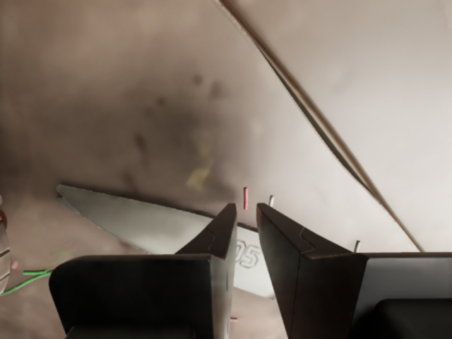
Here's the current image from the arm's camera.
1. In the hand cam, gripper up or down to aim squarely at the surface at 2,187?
up
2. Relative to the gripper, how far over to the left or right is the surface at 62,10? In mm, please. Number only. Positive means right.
-83
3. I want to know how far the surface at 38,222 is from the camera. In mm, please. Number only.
119
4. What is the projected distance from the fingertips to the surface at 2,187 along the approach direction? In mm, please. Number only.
6
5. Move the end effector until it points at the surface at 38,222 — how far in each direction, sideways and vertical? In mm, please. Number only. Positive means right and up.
[-126, -12]
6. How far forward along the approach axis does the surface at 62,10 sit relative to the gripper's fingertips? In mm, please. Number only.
6
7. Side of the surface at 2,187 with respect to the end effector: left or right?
left
